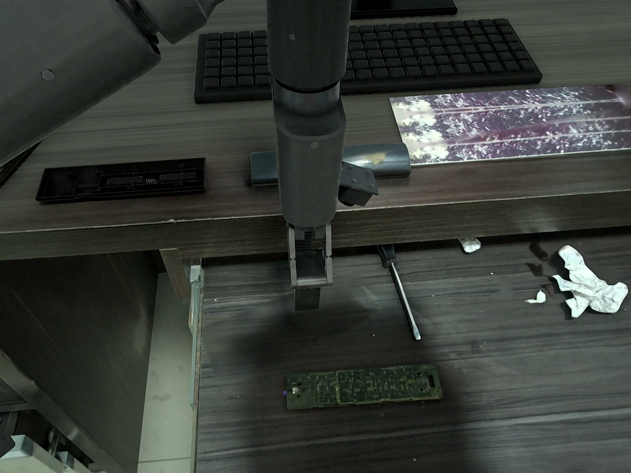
Query: What's the range from the camera to the green circuit board seen at (387, 379) (cm)?
Result: 53.0
Query: Guess how far the keyboard seen at (452, 62) is from the lens. (in cm)
Result: 67.2
Query: Find the distance between the keyboard seen at (452, 62) and point (265, 50). (in cm)
Result: 24.2
